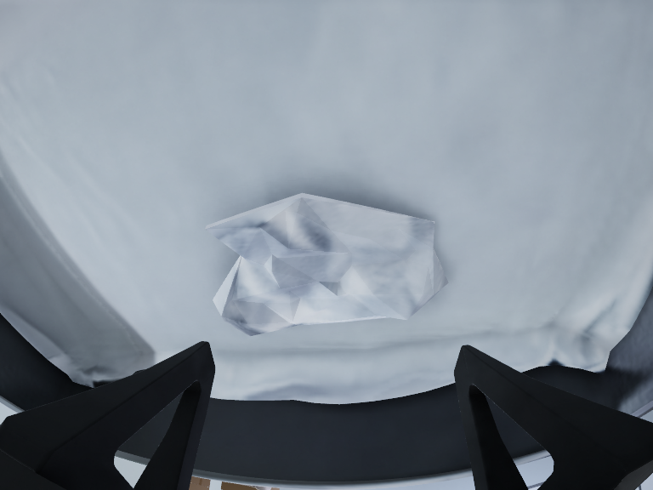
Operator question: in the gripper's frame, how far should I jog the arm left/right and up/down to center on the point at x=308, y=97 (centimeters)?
0.9 cm to the left and 8.5 cm up
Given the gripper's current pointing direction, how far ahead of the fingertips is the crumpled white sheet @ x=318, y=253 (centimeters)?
~2.3 cm
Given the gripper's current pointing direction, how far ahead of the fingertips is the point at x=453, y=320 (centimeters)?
~6.1 cm
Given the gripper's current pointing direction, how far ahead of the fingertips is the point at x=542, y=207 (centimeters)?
~3.0 cm
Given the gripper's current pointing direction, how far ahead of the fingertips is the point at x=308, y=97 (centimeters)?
~1.5 cm
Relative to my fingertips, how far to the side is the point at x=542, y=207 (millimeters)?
86 mm to the right
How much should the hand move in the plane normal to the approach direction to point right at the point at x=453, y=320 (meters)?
0.068 m to the right and 0.027 m down
